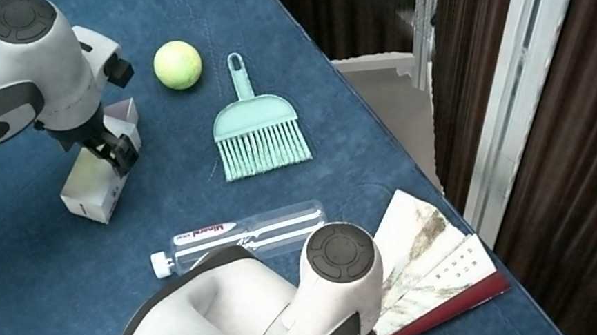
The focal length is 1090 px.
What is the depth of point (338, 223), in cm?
110.0
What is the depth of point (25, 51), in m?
1.13
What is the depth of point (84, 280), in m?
1.45
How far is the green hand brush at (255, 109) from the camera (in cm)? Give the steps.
Physical size ≈ 10.6 cm
Edges: (214, 122), (286, 101)
Size in pixels = √((286 - 214)² + (122 - 101)²) = 75 px
Depth = focal length · physical size / size in pixels = 1090 · 10.6 / 75 = 154.1 cm
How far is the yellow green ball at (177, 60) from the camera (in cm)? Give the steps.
Physical size ≈ 6.6 cm
Edges: (177, 41), (177, 88)
Size in pixels = 88 - 41 = 47 px
Depth = focal length · physical size / size in pixels = 1090 · 6.6 / 47 = 153.1 cm
